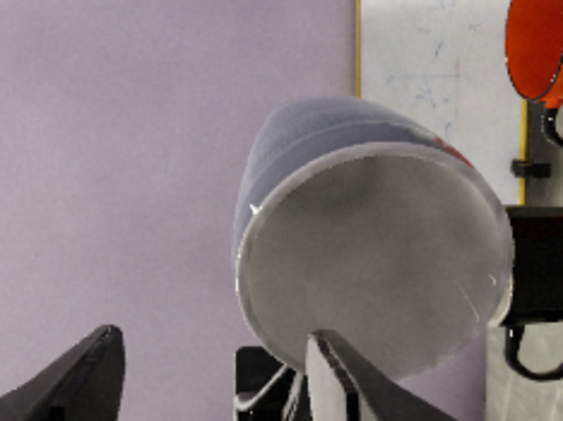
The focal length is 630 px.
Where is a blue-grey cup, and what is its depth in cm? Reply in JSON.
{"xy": [333, 203], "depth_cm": 23.6}
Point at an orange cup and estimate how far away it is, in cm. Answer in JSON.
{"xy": [559, 30], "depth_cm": 46.7}
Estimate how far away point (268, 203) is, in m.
0.15
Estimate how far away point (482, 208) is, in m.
0.16
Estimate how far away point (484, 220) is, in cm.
16.3
